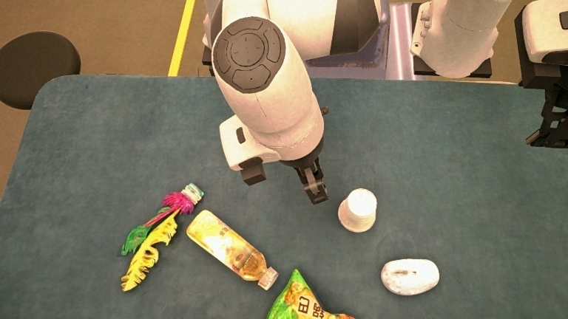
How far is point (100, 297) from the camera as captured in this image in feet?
2.602

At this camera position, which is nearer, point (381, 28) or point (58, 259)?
point (58, 259)

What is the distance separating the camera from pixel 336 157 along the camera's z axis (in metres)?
0.884

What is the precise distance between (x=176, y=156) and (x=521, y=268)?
0.726 metres

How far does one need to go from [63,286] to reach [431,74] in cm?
90.1

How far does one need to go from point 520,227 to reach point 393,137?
301 millimetres

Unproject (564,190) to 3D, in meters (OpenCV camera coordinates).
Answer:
(0.567, 0.063, 0.833)

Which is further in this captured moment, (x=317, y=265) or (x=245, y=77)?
(x=317, y=265)

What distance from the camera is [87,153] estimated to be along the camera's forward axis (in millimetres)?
916

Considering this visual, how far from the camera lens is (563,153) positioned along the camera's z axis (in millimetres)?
864

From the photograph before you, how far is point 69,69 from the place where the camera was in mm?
1313

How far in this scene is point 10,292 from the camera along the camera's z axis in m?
0.805

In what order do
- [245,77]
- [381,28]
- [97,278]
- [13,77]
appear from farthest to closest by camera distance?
[13,77] → [381,28] → [97,278] → [245,77]

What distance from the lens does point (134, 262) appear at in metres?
0.804

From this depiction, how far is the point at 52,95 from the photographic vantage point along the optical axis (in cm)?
98.2

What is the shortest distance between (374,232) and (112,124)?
0.628 metres

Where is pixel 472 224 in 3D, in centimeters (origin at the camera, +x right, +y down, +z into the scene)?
(37.2, 12.9, 81.4)
